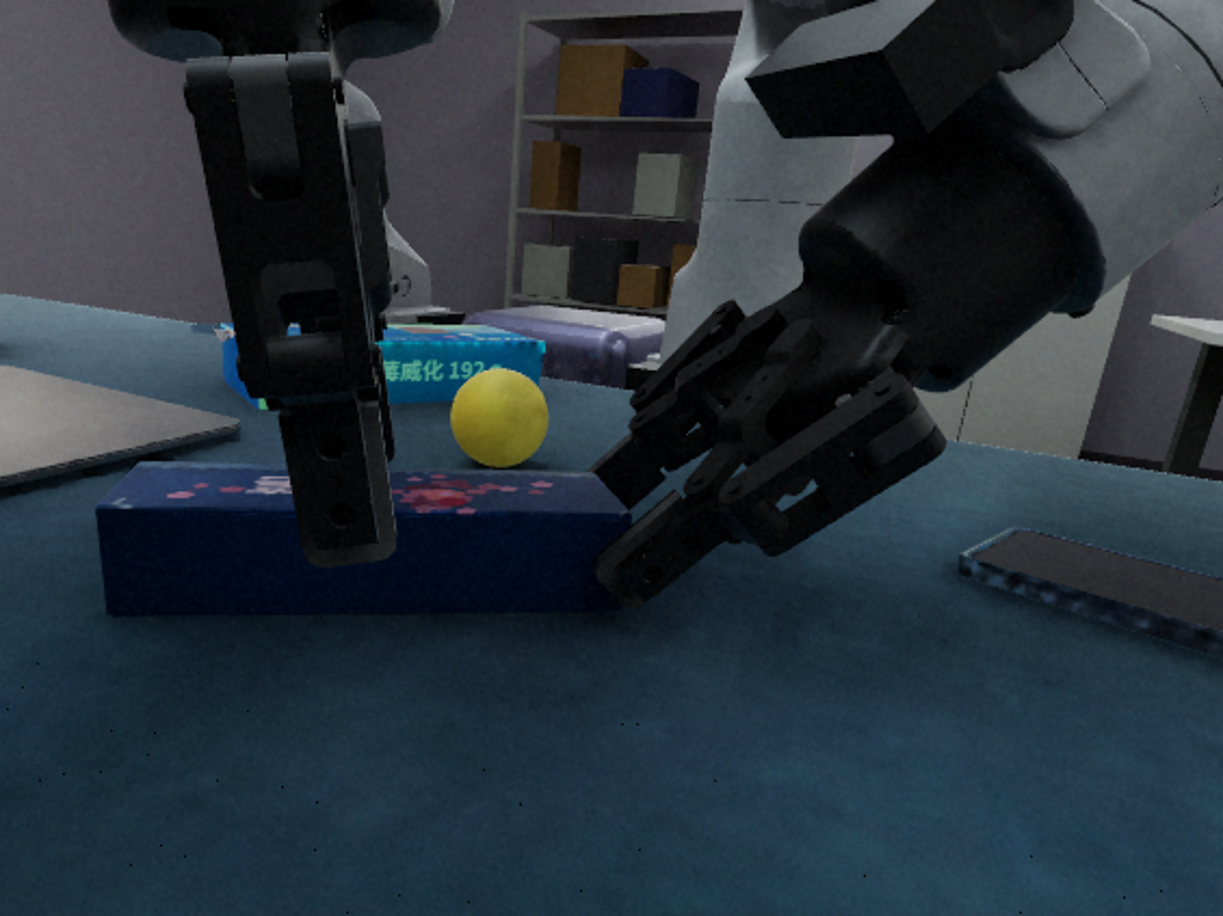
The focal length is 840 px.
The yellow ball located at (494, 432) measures 0.05 meters across.
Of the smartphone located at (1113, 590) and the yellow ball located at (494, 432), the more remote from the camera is the yellow ball.
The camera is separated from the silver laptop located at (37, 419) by 0.43 meters.
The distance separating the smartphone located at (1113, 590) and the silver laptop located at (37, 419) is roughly 0.49 meters.
